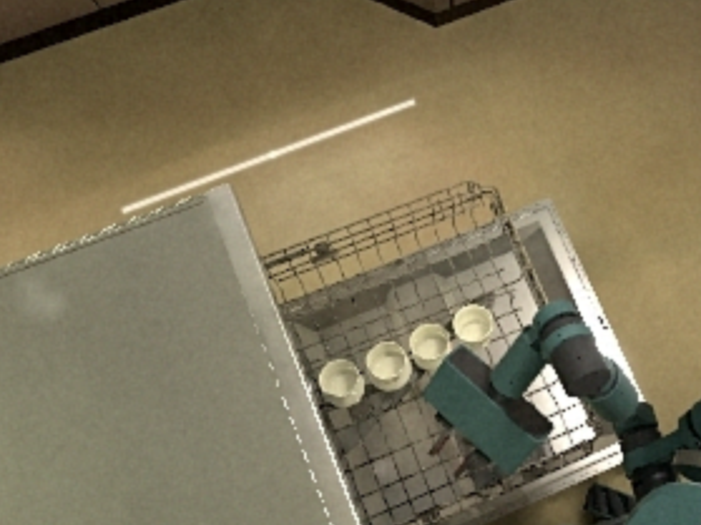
far object the spot at pixel (46, 280) vs the spot at pixel (506, 508): spot at pixel (506, 508)
depth to the spot at pixel (23, 440) (centimeters): 125
the spot at pixel (144, 197) observed depth (centimeters): 224
Euclidean the spot at pixel (144, 197)–the spot at pixel (280, 154) (centimeters): 33
point-to-point distance the spot at pixel (310, 481)–the spot at pixel (46, 280) (centimeters): 46
